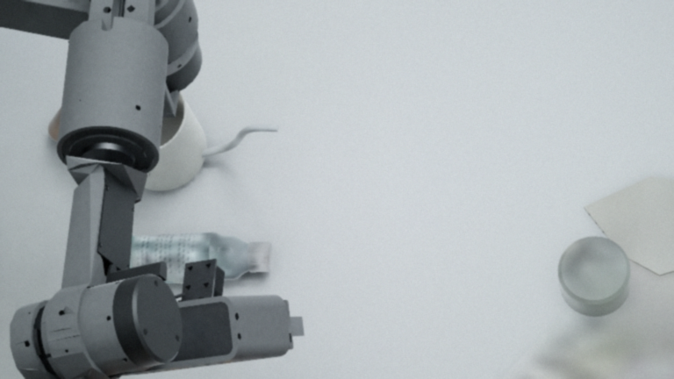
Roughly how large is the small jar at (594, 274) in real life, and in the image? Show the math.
True size ≈ 6.8 cm
Edge pixels: (594, 236), (594, 316)
Apparent size = 316 - 236 = 80 px
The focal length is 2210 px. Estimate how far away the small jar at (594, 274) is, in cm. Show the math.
Distance = focal length * true size / apparent size = 2210 * 6.8 / 80 = 187.8 cm
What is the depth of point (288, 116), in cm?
196.1
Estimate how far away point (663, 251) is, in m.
1.868
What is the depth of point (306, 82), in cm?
197.0
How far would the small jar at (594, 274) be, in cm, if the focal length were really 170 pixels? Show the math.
Distance = focal length * true size / apparent size = 170 * 6.8 / 80 = 14.4 cm
